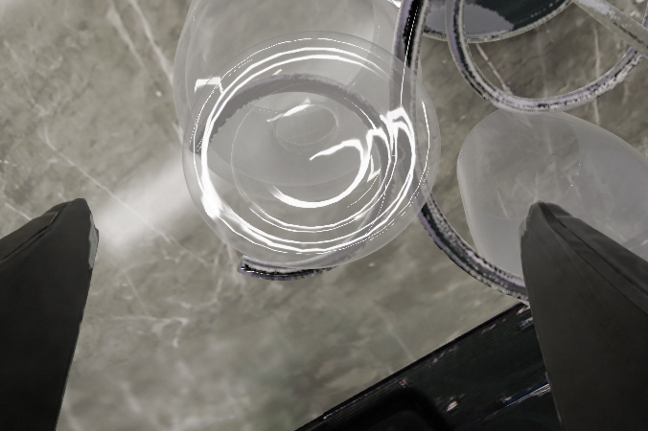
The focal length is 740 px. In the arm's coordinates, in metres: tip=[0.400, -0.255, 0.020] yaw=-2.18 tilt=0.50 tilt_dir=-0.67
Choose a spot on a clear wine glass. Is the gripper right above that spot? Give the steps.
Clear wine glass: at (280, 180)
Spot straight below the gripper: (301, 141)
Offset right in the image ~ -0.005 m
Offset up in the image ~ -0.008 m
Image right, in the arm's axes = (cos(yaw), sin(yaw)) = (cos(-2.18), sin(-2.18)) = (-0.572, -0.820)
Image up, in the arm's axes = (-sin(yaw), cos(yaw)) = (0.820, -0.572)
Move = offset right * image right + offset up * image up = -0.005 * (-0.572, -0.820) + (-0.008) * (0.820, -0.572) = (-0.004, 0.009) m
Goal = tip + move = (0.400, -0.255) + (-0.004, 0.009) = (0.396, -0.246) m
Distance to move = sqrt((-0.004)**2 + 0.009**2) = 0.010 m
Lined up (within 0.02 m)? 0.010 < 0.02, so yes
